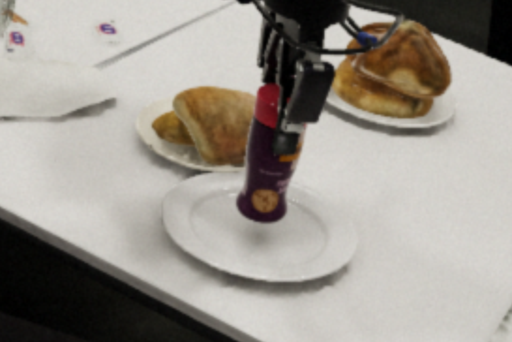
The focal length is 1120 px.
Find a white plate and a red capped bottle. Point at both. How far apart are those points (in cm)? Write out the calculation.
White plate: at (302, 233), depth ~ 107.5 cm
Red capped bottle: at (265, 188), depth ~ 100.7 cm
Gap in the image plane ~ 5.2 cm
Depth gap = 107.5 - 100.7 = 6.8 cm
Straight-line distance = sqrt(gap in the image plane**2 + depth gap**2) = sqrt(5.2**2 + 6.8**2) = 8.6 cm
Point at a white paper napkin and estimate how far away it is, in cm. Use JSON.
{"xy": [40, 87], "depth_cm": 119.5}
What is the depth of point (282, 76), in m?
0.938
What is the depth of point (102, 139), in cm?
114.5
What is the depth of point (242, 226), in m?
1.065
